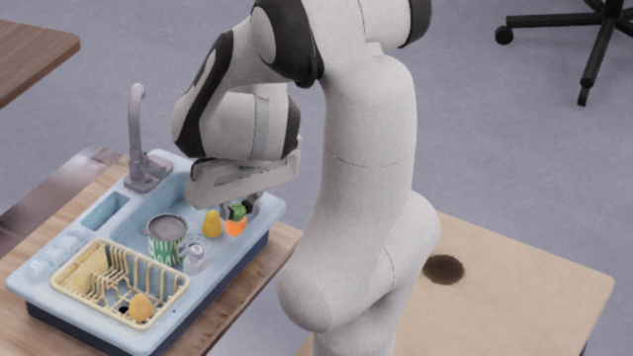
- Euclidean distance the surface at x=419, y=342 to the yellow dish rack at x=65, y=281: 55cm
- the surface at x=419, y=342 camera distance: 196cm
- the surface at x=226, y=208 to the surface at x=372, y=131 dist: 60cm
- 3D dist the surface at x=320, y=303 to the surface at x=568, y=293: 69cm
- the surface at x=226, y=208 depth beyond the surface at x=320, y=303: 46cm
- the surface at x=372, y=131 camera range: 141cm
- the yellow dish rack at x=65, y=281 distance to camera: 188cm
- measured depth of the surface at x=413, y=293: 205cm
